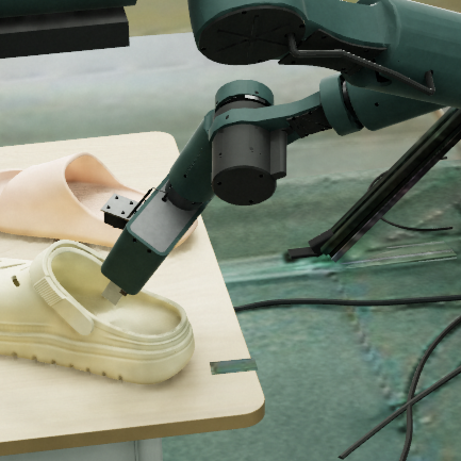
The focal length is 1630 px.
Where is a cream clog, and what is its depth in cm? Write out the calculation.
Position in the image: (133, 332)
Edge pixels: (59, 365), (85, 246)
Span in the image = √((85 − 59)² + (365 − 246)²) = 122 px
Real span ≈ 12.1 cm
Distance from the camera = focal length × real span ÷ span in the image = 1630 × 12.1 ÷ 122 = 161.7 cm
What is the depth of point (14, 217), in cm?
181.5
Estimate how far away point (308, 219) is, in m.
3.098
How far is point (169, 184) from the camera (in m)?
1.490
